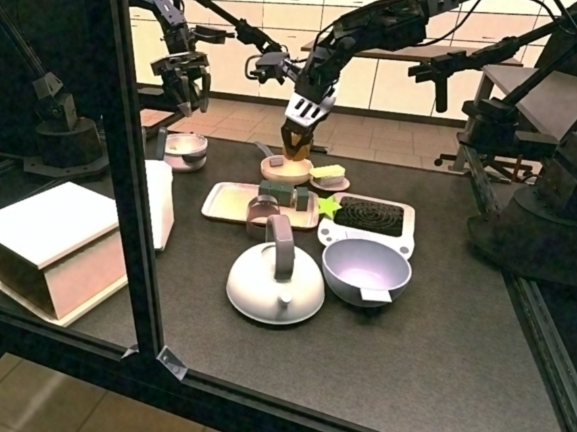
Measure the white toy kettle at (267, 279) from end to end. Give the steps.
Physical size ≈ 12.2 cm
Edge pixels: (231, 301), (308, 255)
Size in the image = √((308 − 231)² + (301 − 255)²) = 90 px
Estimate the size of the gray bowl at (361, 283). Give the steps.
Physical size ≈ 12.1 cm
Edge pixels: (325, 247), (399, 293)
Size in the image = √((399 − 325)² + (293 − 247)²) = 87 px
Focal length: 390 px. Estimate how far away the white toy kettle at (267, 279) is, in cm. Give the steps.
Depth = focal length × physical size / size in the image = 390 × 12.2 / 90 = 52.9 cm
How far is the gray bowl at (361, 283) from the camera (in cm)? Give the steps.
Depth = focal length × physical size / size in the image = 390 × 12.1 / 87 = 54.2 cm
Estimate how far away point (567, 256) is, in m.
0.578
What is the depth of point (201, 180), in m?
0.875
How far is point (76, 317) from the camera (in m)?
0.505
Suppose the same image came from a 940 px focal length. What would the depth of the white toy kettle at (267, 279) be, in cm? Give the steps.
Depth = focal length × physical size / size in the image = 940 × 12.2 / 90 = 127.4 cm
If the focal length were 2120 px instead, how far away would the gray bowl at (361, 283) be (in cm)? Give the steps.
Depth = focal length × physical size / size in the image = 2120 × 12.1 / 87 = 294.9 cm
